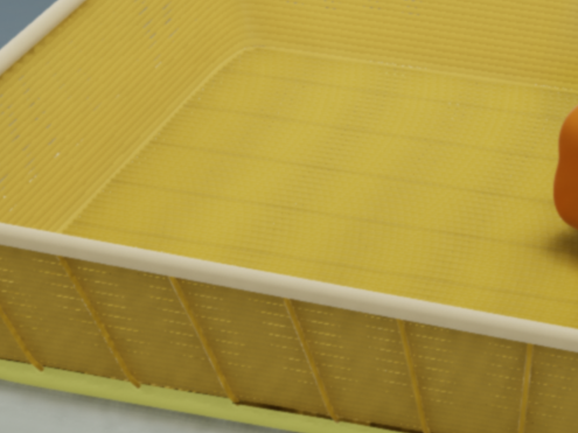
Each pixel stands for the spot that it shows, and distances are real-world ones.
direct distance the point at (77, 362)–the point at (397, 33):
35.6 cm.
z offset the point at (402, 22) from the point at (150, 404):
30.3 cm.
the point at (397, 33) depth value:
148.3 cm.
which nearer the point at (77, 362) vs the point at (369, 93):
The point at (77, 362).
